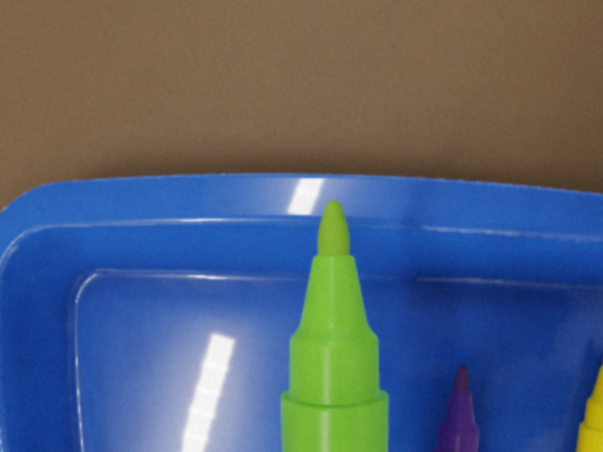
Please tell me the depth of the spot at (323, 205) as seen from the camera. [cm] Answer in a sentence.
From where the picture was taken, the spot at (323, 205) is about 11.9 cm away.
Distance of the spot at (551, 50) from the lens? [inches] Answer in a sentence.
The distance from the camera to the spot at (551, 50) is 5.9 in.
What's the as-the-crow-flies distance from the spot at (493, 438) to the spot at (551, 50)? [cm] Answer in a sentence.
The Euclidean distance from the spot at (493, 438) to the spot at (551, 50) measures 13.5 cm.
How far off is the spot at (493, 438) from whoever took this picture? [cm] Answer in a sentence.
The spot at (493, 438) appears at a camera distance of 13.3 cm.
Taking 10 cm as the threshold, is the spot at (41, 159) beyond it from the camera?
yep
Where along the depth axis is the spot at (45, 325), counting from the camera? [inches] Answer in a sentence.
Relative to the camera, the spot at (45, 325) sits at a depth of 5.6 in.
